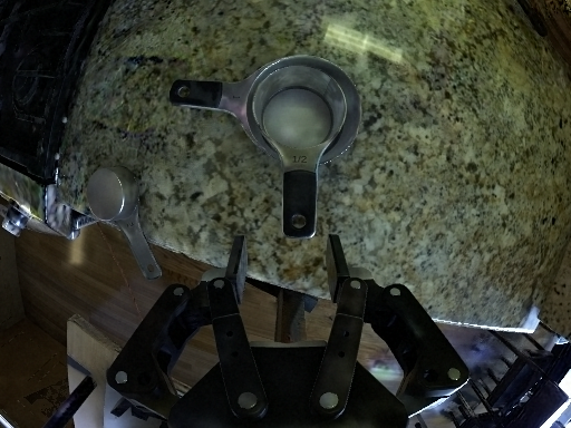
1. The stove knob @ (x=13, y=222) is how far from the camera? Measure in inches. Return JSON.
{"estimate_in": 9.0}
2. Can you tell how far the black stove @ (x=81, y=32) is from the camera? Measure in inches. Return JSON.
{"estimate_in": 7.3}
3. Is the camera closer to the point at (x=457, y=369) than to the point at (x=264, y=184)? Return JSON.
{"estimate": true}
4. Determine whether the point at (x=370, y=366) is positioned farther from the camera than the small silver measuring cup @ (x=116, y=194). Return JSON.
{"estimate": true}
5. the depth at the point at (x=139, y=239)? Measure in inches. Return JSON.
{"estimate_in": 9.6}
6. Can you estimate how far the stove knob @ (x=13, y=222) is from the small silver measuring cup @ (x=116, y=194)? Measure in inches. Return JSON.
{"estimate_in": 9.3}
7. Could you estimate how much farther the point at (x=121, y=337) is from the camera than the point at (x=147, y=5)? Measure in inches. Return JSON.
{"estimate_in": 44.9}
